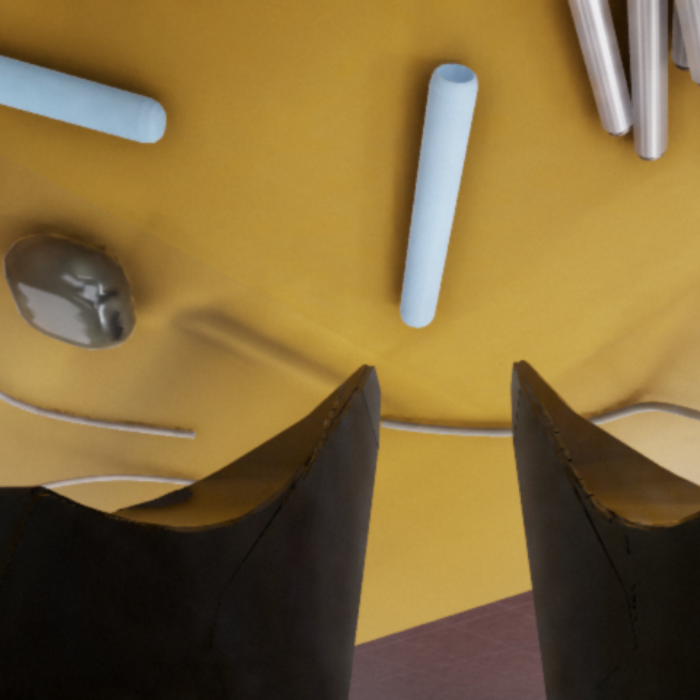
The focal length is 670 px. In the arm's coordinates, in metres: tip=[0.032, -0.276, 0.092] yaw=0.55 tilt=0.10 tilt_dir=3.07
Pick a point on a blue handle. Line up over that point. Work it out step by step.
Blue handle: at (445, 145)
Where the gripper would land: (468, 138)
Offset right in the image ≈ -0.006 m
Offset up in the image ≈ 0.001 m
Image right, in the arm's axes = (cos(yaw), sin(yaw)) = (cos(0.55), sin(0.55)) = (0.853, 0.523)
Image up, in the arm's axes = (-sin(yaw), cos(yaw)) = (-0.523, 0.853)
Move = offset right × image right + offset up × image up = -0.006 × (0.853, 0.523) + 0.001 × (-0.523, 0.853) = (-0.006, -0.002) m
Target = tip + move = (0.032, -0.276) + (-0.006, -0.002) = (0.026, -0.278) m
Length of the move = √((-0.006)² + (-0.002)²) = 0.006 m
Lined up before moving (within 0.02 m)? 0.006 < 0.02, so yes
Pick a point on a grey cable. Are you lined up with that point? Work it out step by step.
Grey cable: at (690, 413)
Where the gripper would land: (468, 138)
Offset right in the image ≈ 0.090 m
Offset up in the image ≈ -0.119 m
Image right, in the arm's axes = (cos(yaw), sin(yaw)) = (cos(0.55), sin(0.55)) = (0.853, 0.523)
Image up, in the arm's axes = (-sin(yaw), cos(yaw)) = (-0.523, 0.853)
Move = offset right × image right + offset up × image up = 0.090 × (0.853, 0.523) + (-0.119) × (-0.523, 0.853) = (0.139, -0.054) m
Target = tip + move = (0.032, -0.276) + (0.139, -0.054) = (0.171, -0.330) m
Length of the move = √(0.139² + (-0.054)²) = 0.149 m
Lined up (within 0.02 m)? 0.149 ≥ 0.02, so no
